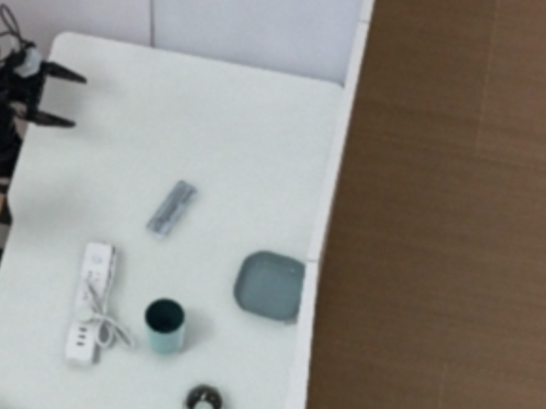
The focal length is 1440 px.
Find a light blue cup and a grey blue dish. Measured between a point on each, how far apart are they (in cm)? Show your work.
Light blue cup: at (170, 321), depth ≈ 263.6 cm
Grey blue dish: at (262, 279), depth ≈ 271.1 cm
Offset across the image ≈ 18.5 cm
Depth offset = 271.1 - 263.6 = 7.5 cm
Distance = sqrt(offset across the image^2 + depth offset^2) = sqrt(18.5^2 + 7.5^2) = 20.0 cm
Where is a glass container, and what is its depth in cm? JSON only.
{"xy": [209, 408], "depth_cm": 259.2}
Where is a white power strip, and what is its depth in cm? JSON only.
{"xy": [91, 274], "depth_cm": 265.8}
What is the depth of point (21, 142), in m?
2.908
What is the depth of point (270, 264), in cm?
272.6
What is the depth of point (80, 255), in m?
2.705
